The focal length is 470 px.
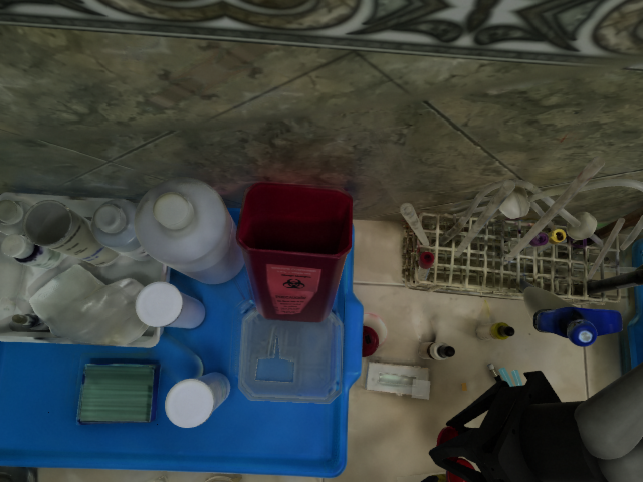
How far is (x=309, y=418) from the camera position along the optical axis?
0.578m

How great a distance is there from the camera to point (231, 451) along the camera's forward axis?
565 mm

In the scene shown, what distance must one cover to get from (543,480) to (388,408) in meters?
0.253

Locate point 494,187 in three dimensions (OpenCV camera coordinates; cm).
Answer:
(17.3, -5.4, 47.2)

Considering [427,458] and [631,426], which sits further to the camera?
[427,458]

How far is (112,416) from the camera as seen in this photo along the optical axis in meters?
0.543

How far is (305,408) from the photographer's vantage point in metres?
0.581

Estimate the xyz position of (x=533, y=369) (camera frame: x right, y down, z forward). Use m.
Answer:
(0.273, 0.165, 0.609)

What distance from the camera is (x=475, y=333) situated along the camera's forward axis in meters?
0.615

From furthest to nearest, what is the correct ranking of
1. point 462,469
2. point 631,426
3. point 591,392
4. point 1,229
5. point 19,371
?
point 591,392 > point 19,371 > point 1,229 > point 462,469 > point 631,426

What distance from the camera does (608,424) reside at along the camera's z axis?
31.2 centimetres

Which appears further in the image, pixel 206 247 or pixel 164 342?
pixel 164 342

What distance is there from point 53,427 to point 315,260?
1.256 feet

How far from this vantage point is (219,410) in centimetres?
57.4

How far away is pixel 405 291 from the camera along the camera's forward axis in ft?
2.038

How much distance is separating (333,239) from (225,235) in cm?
15.4

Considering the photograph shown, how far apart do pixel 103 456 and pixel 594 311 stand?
1.757 feet
